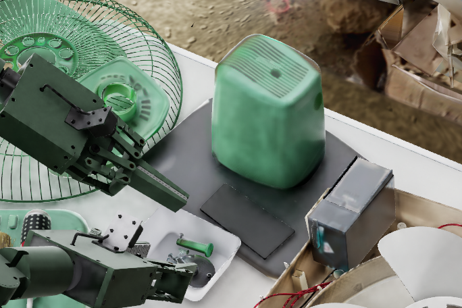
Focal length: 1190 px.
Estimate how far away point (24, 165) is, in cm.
144.4
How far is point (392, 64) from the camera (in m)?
2.334
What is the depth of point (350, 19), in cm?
242.5
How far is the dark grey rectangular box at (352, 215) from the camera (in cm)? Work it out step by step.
Physical size ≈ 12.6 cm
Edge pixels: (316, 261), (390, 169)
Size in the image = √((390 − 316)² + (261 − 169)²) = 118 px
Distance from the camera = focal length × physical size ÷ size in the image = 1190 × 12.6 ÷ 118 = 127.1 cm
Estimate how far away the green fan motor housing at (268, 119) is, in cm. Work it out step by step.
Physical size ≈ 17.3 cm
Edge pixels: (268, 36), (268, 184)
Size in the image = 184 − 36 = 148 px
Distance from the camera = focal length × physical size ÷ size in the image = 1190 × 17.3 ÷ 148 = 139.1 cm
